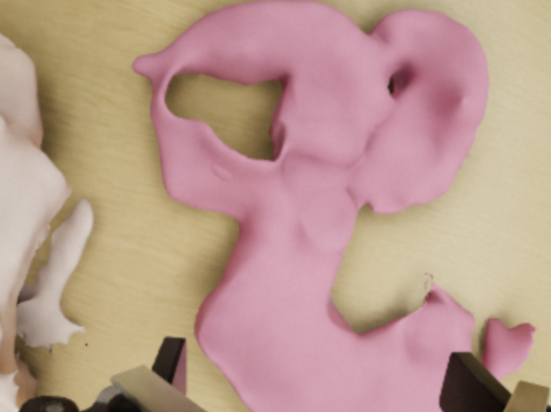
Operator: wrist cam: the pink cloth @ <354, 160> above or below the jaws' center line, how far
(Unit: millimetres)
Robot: 60 millimetres up
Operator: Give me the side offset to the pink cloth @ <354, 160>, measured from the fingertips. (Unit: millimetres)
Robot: 28 millimetres to the right
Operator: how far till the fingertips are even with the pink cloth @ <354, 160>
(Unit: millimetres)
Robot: 92 millimetres
